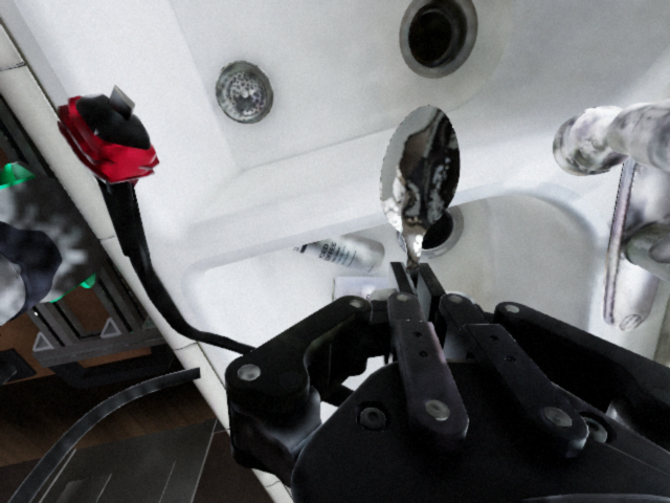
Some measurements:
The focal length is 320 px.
* **range to the sink strainer at column 248, row 102 from gripper tips:** 42.0 cm
